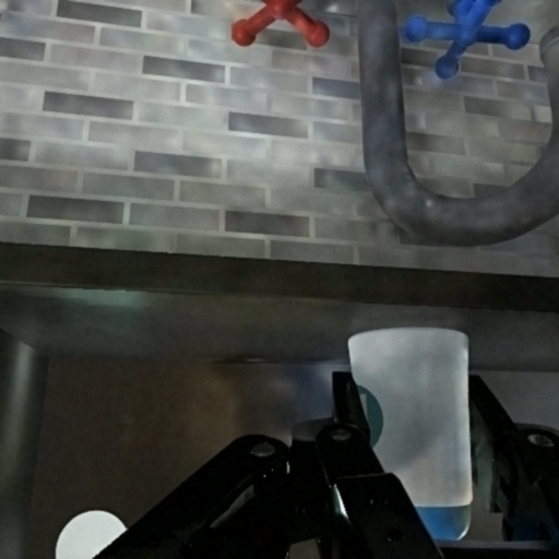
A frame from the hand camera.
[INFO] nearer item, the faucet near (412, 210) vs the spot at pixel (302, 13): the faucet near (412, 210)
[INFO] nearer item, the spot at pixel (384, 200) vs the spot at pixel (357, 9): the spot at pixel (384, 200)
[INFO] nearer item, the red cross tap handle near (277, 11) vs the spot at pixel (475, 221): the spot at pixel (475, 221)
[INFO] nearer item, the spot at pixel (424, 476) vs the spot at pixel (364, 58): the spot at pixel (424, 476)
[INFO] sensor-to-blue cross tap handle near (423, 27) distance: 24.4 centimetres
